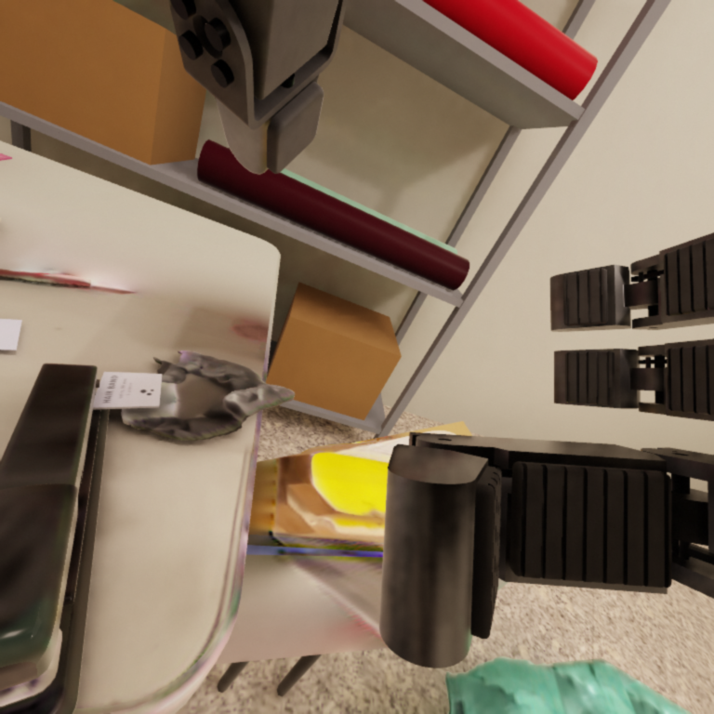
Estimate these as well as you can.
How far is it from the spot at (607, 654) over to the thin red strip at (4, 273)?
They're about 166.7 cm apart.
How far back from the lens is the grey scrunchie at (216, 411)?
23.9 cm from the camera.
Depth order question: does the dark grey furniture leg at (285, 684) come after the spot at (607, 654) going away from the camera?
no
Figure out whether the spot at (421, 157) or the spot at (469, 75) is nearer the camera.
Should be the spot at (469, 75).
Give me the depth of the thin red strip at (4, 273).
27.1 cm or so.
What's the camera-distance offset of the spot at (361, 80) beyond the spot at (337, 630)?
Roughly 70.2 cm farther from the camera.
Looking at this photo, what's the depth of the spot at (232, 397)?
25.2 cm or so.
